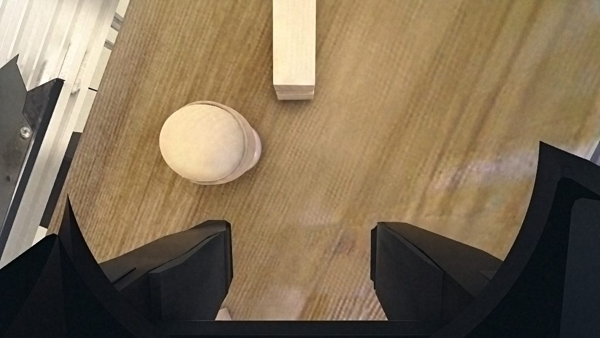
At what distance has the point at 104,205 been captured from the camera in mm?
177

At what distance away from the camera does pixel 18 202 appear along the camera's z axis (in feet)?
0.588

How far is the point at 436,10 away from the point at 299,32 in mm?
122

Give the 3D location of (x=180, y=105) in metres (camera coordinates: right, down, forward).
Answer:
(-0.100, -0.053, 0.172)

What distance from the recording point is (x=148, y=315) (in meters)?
0.037

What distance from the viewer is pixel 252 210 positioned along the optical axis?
0.178m

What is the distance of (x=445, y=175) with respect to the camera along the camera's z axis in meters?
0.176

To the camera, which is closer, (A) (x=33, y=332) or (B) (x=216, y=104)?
(A) (x=33, y=332)

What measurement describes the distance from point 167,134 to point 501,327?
0.378 feet

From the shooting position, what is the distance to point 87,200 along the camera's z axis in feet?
0.579

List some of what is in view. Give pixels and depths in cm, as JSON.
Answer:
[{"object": "wooden egg cup", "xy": [252, 139], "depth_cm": 12.5}, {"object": "wooden plank", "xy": [291, 74], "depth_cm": 14.1}]

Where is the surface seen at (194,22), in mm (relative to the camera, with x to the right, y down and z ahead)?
(-86, -120, 168)

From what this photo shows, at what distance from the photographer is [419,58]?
17.0 centimetres

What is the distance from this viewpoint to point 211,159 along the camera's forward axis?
100mm

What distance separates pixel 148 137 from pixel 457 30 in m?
0.272

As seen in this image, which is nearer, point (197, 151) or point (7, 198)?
point (197, 151)

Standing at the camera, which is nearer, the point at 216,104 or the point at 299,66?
the point at 216,104

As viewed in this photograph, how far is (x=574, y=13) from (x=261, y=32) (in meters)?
0.257
